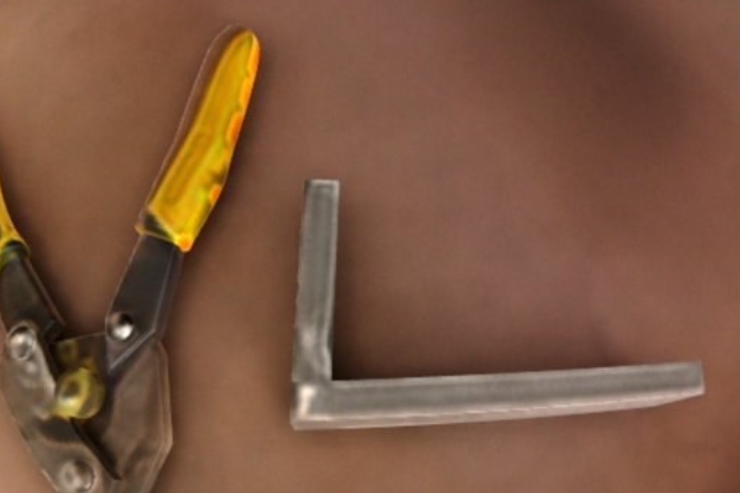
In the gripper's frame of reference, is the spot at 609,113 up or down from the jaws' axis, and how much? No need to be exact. 7 cm up.
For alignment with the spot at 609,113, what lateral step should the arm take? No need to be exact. 14 cm right.
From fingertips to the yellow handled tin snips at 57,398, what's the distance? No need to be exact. 13 cm.
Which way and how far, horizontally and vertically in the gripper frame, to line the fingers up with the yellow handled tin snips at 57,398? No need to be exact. 9 cm left, 3 cm down.
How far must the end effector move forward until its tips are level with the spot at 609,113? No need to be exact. 18 cm.
